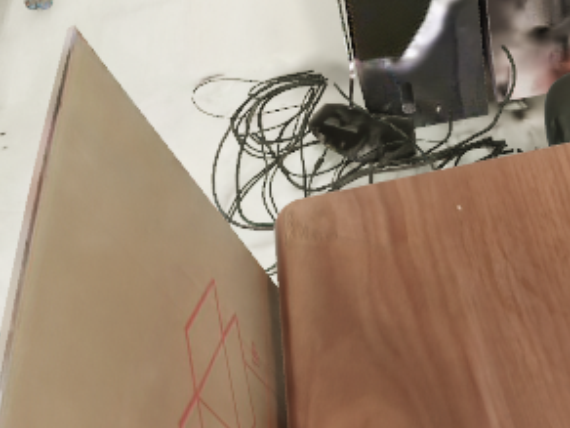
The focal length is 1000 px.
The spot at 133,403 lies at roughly 0.373 meters from the camera.
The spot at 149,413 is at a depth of 0.381 meters.
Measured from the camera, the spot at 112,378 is 0.366 meters away.
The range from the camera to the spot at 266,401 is 0.494 meters.
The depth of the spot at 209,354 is 0.452 meters.
